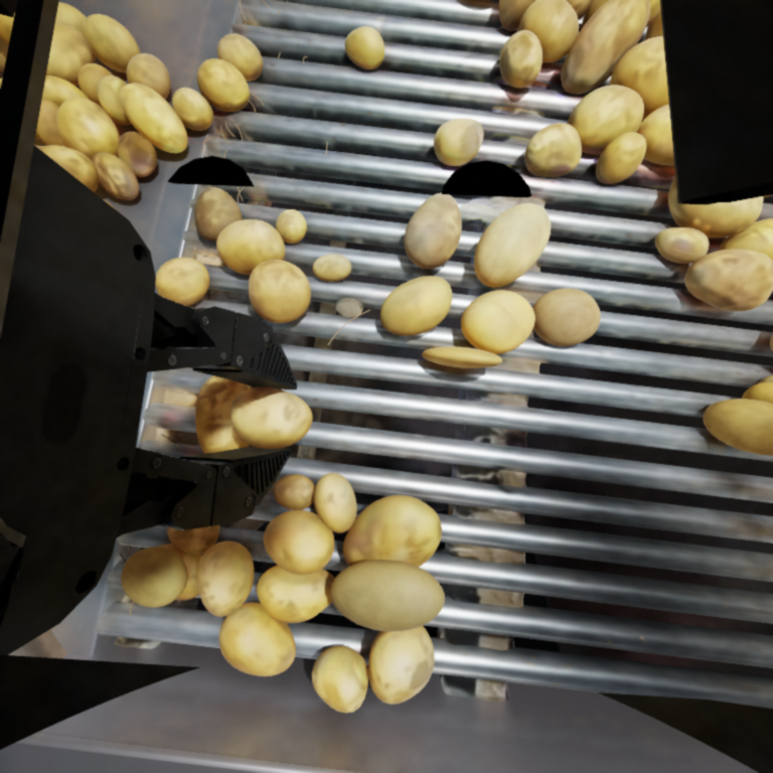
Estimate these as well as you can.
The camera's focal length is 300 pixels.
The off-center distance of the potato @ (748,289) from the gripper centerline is 34.8 centimeters to the right.
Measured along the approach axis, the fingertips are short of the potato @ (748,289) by 4.0 centimeters.
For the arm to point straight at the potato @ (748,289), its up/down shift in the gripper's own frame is 9.8 centimeters up.
